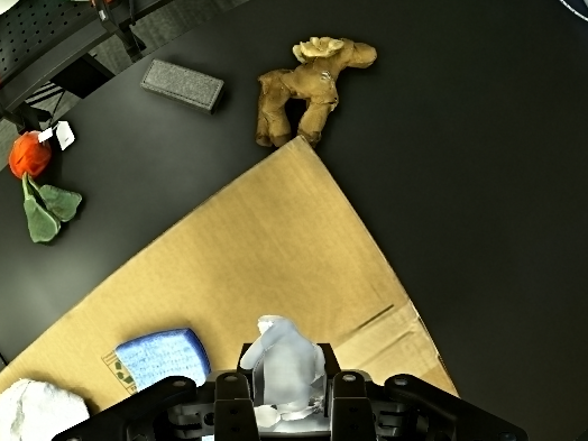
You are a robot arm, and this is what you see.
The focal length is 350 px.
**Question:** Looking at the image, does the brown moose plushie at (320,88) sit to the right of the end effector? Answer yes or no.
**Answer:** Yes

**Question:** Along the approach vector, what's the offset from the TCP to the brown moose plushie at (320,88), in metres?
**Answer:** The brown moose plushie at (320,88) is 0.319 m ahead.

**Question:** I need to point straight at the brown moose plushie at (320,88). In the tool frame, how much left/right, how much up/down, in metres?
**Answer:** Aligning the claw with the brown moose plushie at (320,88) in gripper coordinates takes 0.055 m to the right and 0.249 m up.

